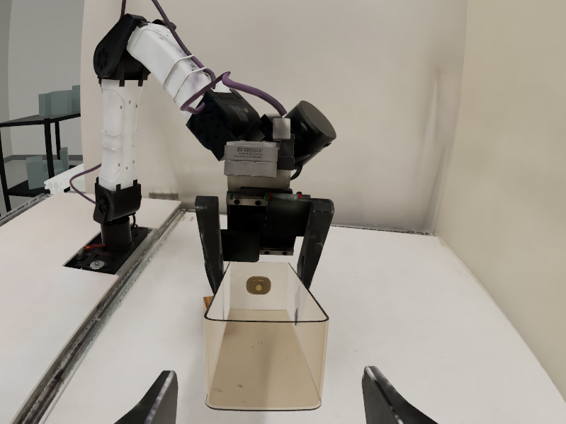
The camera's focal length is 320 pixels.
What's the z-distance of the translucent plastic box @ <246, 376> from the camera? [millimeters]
172 millimeters.
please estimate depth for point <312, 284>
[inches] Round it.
23 inches.
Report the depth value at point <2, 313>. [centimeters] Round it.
36 centimeters.
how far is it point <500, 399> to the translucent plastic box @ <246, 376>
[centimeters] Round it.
40 centimeters.
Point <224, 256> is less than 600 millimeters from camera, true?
Yes.
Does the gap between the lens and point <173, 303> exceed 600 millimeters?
No.
